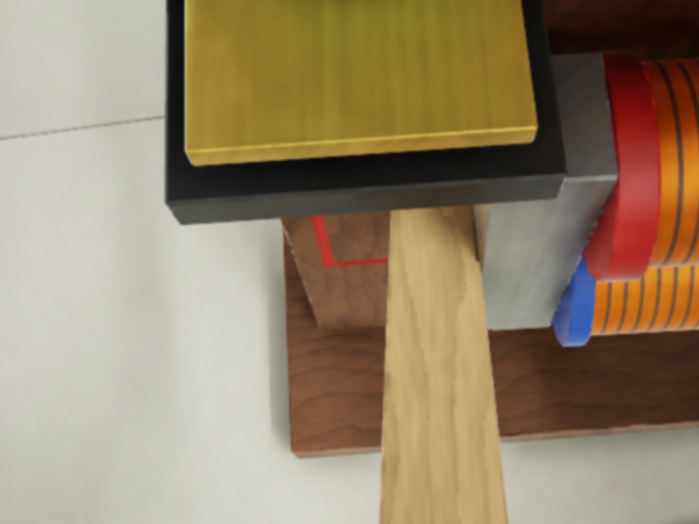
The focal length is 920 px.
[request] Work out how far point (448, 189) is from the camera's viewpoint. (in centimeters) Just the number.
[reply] 7.5
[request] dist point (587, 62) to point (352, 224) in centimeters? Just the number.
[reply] 9.9
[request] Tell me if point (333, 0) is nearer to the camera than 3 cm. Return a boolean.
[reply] False
